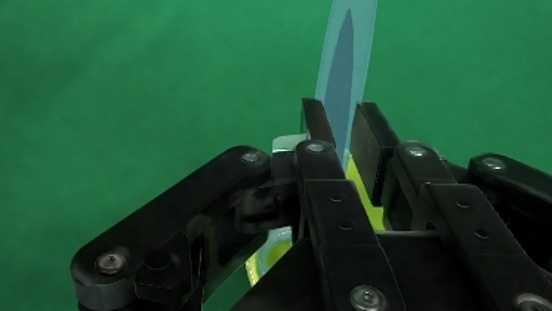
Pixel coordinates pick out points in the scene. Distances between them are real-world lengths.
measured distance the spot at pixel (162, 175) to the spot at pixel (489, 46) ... 258 mm
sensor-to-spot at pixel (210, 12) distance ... 342 mm
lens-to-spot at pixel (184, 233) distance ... 91 mm
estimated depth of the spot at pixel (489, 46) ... 339 mm
